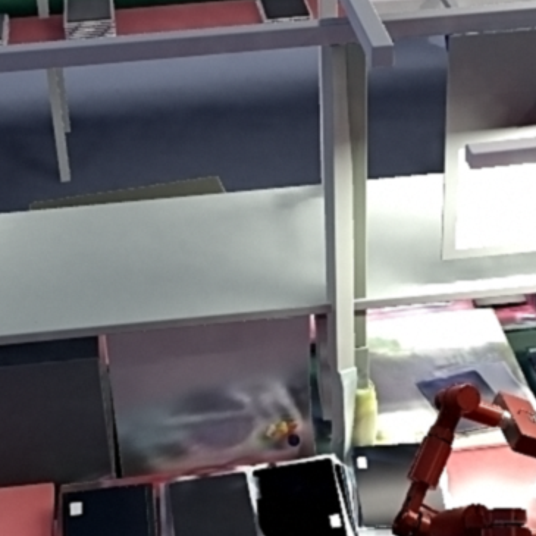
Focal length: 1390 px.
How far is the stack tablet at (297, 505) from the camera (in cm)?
297.4
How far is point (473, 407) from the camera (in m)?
2.67
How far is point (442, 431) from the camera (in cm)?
266.9
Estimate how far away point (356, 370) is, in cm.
305.0
